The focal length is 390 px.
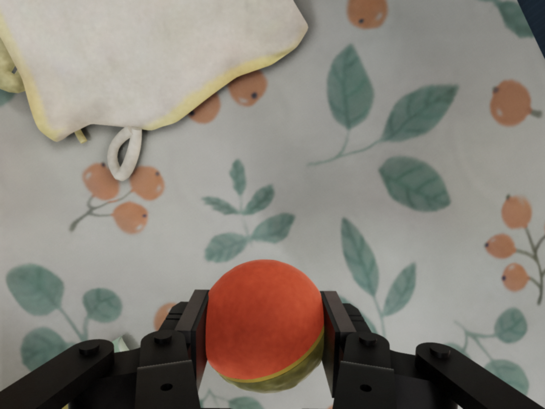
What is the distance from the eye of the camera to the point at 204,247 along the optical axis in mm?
226

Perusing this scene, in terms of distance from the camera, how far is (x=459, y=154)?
220mm

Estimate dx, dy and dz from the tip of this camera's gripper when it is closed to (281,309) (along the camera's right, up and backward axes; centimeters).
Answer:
(0.6, 1.0, 2.2)

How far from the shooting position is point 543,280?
0.765 ft

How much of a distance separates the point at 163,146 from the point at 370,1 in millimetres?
136

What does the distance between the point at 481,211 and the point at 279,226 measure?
118 millimetres

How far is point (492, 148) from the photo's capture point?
220mm

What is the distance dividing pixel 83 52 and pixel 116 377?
151mm

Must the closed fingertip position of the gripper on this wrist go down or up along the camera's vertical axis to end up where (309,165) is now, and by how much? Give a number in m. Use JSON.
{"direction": "up", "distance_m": 0.067}

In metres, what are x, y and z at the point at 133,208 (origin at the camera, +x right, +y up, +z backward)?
(-0.079, -0.002, -0.221)

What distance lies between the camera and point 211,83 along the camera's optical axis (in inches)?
7.97

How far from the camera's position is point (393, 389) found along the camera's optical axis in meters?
0.08

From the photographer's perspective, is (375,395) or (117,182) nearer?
(375,395)

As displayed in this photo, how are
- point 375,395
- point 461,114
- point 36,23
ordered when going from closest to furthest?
point 375,395 < point 36,23 < point 461,114

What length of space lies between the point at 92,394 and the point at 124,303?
13.8cm

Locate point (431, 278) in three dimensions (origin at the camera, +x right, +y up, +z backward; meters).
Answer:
(0.095, -0.044, -0.231)

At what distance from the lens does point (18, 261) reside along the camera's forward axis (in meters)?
0.23

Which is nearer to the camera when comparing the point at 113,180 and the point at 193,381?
the point at 193,381

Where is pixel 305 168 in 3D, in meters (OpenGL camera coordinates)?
(0.018, 0.020, -0.220)

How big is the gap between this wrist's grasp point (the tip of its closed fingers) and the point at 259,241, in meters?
0.08

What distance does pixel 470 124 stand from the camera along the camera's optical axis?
0.22 meters

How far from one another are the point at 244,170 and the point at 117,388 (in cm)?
13.8

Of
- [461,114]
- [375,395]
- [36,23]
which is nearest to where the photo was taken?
[375,395]

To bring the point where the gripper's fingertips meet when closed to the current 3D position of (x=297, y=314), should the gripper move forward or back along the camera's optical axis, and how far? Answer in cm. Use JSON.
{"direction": "back", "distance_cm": 2.0}

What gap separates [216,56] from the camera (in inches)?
7.69

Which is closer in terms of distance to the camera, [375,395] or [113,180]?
[375,395]

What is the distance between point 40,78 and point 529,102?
0.841ft
